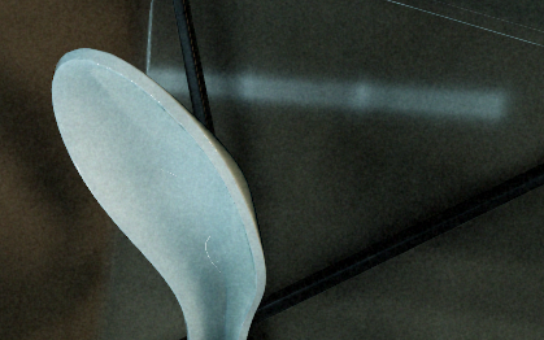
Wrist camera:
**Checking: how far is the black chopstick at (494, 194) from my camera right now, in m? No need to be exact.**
0.12 meters

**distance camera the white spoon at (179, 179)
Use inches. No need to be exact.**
3 inches

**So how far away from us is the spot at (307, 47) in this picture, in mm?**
124 millimeters

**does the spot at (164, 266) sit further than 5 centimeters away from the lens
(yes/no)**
yes

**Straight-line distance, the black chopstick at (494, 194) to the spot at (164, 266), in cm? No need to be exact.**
10 centimeters

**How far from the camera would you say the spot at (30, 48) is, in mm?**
100 millimeters

